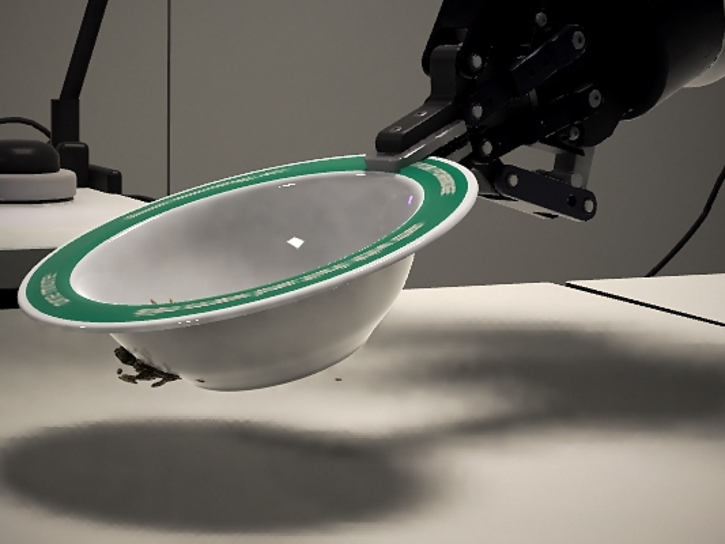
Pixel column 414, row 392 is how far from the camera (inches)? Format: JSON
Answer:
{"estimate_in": 29.9}
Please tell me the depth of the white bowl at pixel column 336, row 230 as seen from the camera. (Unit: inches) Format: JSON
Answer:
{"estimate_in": 26.9}
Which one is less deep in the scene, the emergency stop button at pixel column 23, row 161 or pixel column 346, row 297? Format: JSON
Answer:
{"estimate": "pixel column 346, row 297"}
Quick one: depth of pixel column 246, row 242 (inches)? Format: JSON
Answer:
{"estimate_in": 27.3}
